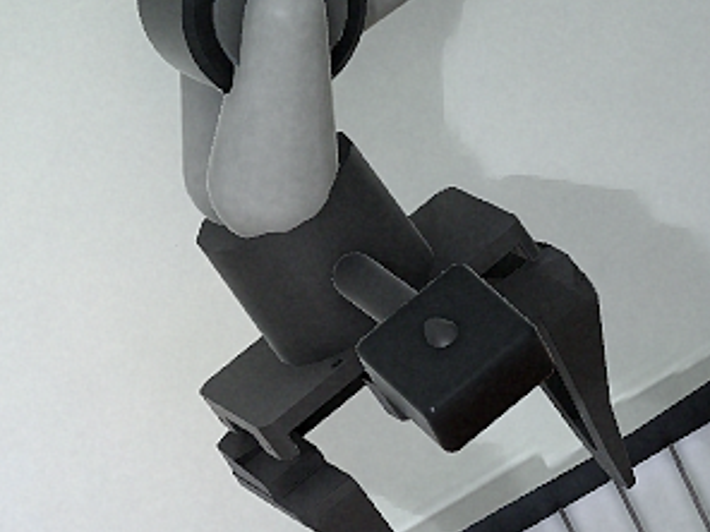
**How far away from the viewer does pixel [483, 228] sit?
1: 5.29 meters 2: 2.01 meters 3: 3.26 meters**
2: 2.01 meters

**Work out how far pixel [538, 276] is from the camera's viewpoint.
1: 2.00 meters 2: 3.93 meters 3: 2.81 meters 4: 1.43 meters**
1: 2.00 meters

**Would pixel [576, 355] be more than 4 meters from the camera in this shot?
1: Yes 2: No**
2: No

